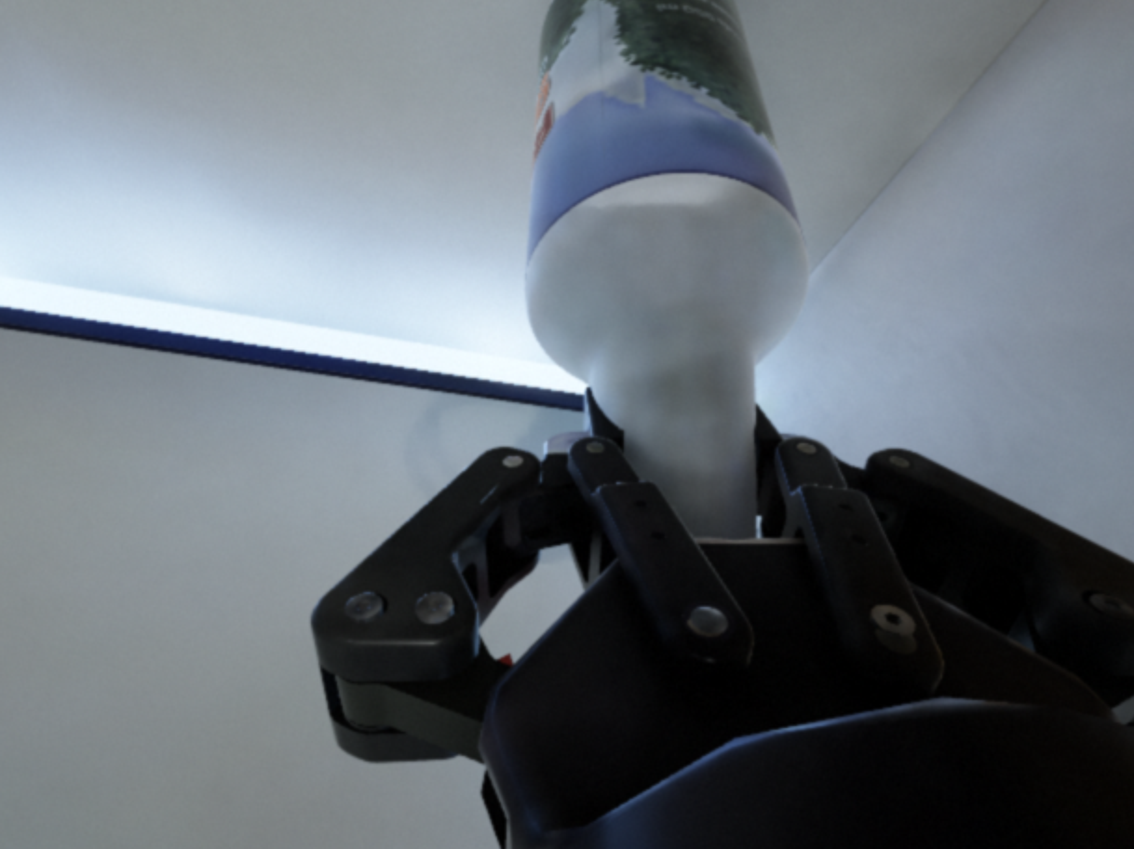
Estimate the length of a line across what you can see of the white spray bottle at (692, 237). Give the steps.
Real size ≈ 7.7 cm
Edges: (529, 227), (806, 244)
Apparent size = √((806 − 529)² + (244 − 227)²) = 278 px
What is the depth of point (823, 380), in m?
0.39
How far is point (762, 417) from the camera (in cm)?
14.9
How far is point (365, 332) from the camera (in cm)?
48.5
